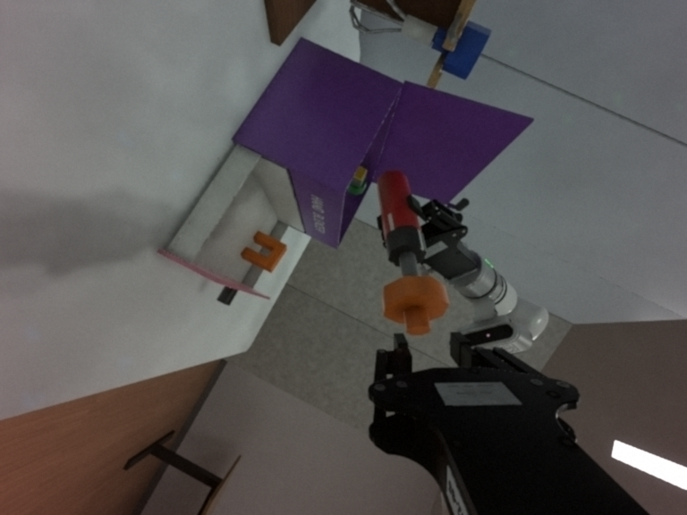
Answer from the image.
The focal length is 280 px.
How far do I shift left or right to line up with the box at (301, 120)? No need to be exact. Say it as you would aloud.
Ten centimetres left
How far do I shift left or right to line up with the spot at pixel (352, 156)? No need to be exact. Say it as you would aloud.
Five centimetres left
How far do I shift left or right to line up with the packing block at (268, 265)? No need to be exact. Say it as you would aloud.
Sixteen centimetres left
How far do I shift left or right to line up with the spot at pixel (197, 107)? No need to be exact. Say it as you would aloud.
Seventeen centimetres left
